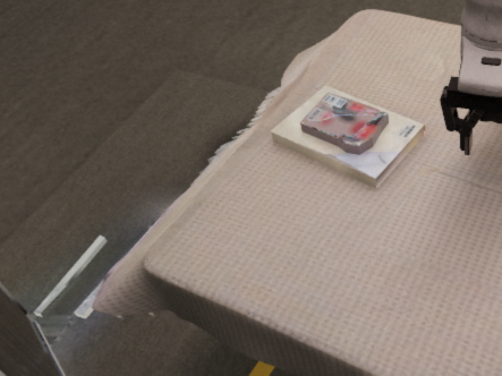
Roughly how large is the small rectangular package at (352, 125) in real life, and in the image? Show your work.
Actual size ≈ 12.2 cm
Endpoints: (313, 107), (378, 138)
Apparent size = sqrt((378 - 313)^2 + (138 - 107)^2) = 72 px
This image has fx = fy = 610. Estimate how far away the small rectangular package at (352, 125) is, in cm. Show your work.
Depth = focal length * actual size / apparent size = 610 * 12.2 / 72 = 103.4 cm
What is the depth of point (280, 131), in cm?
100.9
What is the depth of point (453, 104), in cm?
70.8
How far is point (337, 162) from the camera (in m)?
0.952
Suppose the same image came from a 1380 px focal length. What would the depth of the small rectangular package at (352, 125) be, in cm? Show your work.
Depth = focal length * actual size / apparent size = 1380 * 12.2 / 72 = 233.8 cm
